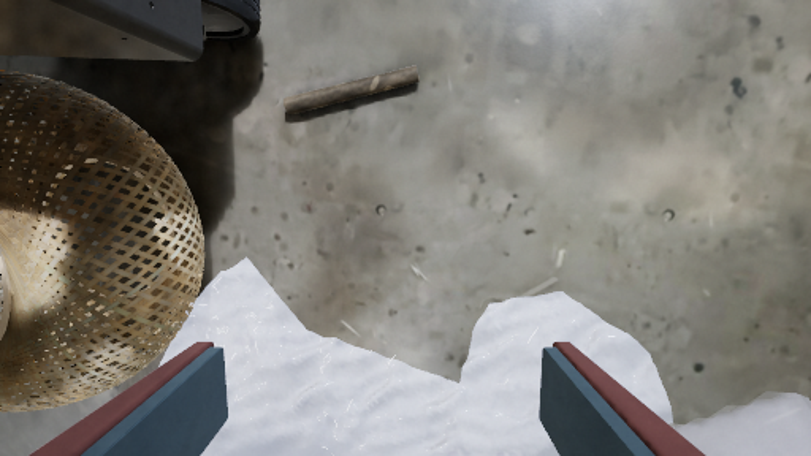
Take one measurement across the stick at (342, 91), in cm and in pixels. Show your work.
Real span ≈ 18.8 cm
Edges: (285, 106), (418, 73)
Span in the image = √((418 - 285)² + (106 - 73)²) = 137 px
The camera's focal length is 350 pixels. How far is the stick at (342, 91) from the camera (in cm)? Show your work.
Depth = focal length · real span / span in the image = 350 · 18.8 / 137 = 48.0 cm
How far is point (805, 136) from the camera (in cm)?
45.1
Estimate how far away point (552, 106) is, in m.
0.475
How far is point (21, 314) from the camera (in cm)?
35.4
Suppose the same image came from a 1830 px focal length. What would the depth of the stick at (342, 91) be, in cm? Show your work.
Depth = focal length · real span / span in the image = 1830 · 18.8 / 137 = 251.1 cm
